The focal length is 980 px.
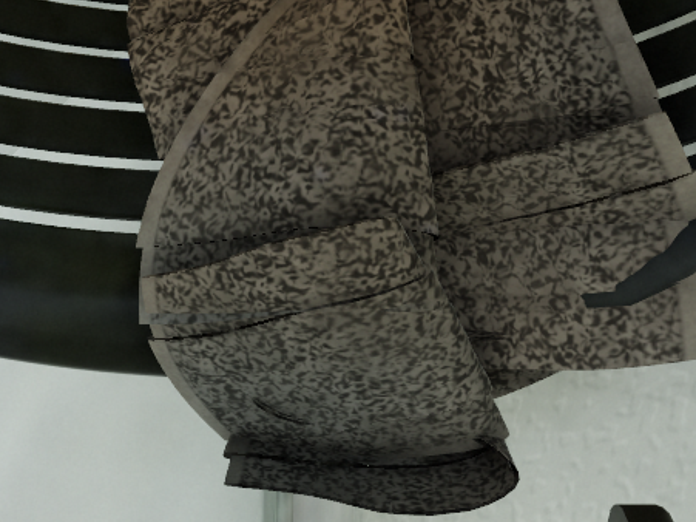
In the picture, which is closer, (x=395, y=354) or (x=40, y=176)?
(x=395, y=354)

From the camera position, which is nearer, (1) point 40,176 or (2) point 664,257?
(2) point 664,257

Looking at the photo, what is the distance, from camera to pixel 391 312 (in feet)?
0.998

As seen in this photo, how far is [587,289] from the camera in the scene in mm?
339

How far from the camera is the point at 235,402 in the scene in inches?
13.40

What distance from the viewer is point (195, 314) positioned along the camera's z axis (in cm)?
31.6

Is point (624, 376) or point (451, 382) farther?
point (624, 376)

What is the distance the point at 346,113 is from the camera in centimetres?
30.6

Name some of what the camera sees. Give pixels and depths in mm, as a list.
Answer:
- grey brown towel (420, 39): 341 mm

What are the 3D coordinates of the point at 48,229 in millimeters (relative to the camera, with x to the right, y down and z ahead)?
(-113, -12, 365)

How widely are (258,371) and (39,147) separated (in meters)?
0.133

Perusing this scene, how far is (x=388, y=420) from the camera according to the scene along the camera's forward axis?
1.107 ft

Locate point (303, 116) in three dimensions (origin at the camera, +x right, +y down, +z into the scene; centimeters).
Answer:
(-1.4, -4.6, 30.9)

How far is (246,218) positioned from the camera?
0.310m

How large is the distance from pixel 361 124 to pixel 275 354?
3.10 inches

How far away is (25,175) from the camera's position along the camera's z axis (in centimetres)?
36.9

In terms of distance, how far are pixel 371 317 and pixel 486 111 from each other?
0.086m

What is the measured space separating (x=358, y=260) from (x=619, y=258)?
9.6 centimetres
